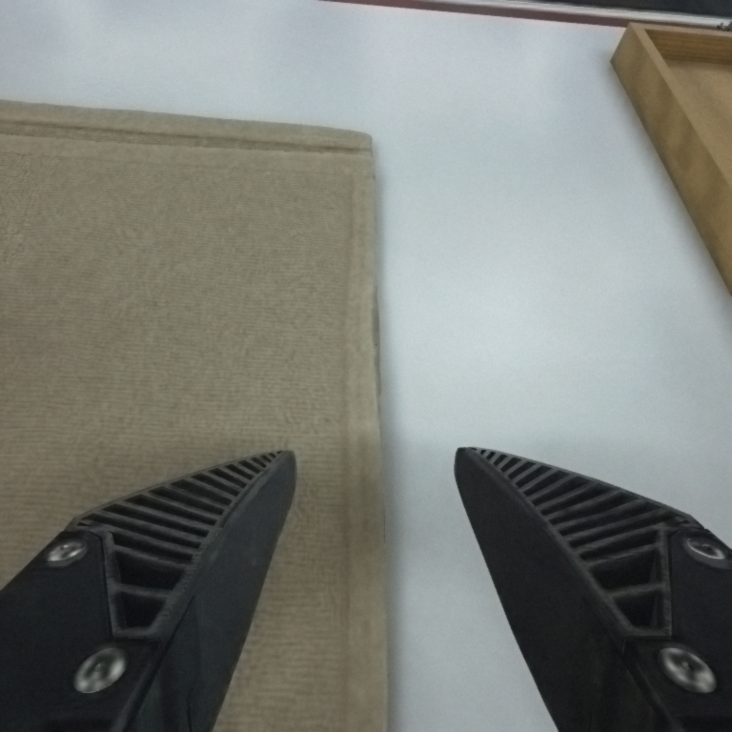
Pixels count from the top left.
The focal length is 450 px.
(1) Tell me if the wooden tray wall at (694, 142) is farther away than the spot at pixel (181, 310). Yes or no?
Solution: Yes.
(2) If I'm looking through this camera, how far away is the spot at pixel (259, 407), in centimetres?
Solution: 15.9 centimetres.
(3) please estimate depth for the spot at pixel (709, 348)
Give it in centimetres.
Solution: 20.2 centimetres.
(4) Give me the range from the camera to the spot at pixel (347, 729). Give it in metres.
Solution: 0.118 metres.
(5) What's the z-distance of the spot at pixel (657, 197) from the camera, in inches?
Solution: 10.0 inches.
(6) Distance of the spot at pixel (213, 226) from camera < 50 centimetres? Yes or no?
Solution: Yes.
